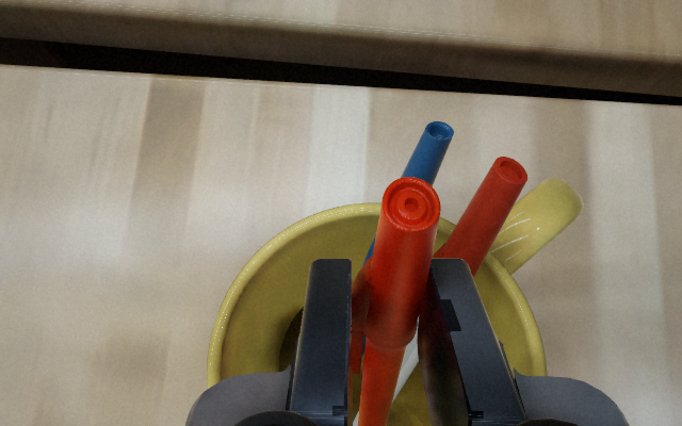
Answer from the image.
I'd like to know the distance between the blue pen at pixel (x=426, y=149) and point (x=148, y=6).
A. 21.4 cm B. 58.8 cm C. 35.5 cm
A.
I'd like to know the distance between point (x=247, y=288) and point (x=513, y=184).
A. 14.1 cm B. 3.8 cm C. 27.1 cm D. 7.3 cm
D.
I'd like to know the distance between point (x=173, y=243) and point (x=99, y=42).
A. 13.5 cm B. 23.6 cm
A.
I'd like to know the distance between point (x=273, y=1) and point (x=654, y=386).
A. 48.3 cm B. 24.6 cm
B.
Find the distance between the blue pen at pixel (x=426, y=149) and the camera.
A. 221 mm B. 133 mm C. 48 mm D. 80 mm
B.
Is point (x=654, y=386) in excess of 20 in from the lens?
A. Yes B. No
B.
